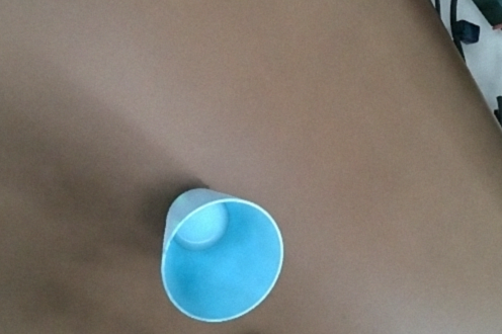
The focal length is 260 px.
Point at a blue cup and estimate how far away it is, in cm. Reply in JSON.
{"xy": [226, 245], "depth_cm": 22.4}
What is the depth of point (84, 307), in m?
0.217
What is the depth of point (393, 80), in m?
0.283
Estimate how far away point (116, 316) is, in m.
0.225
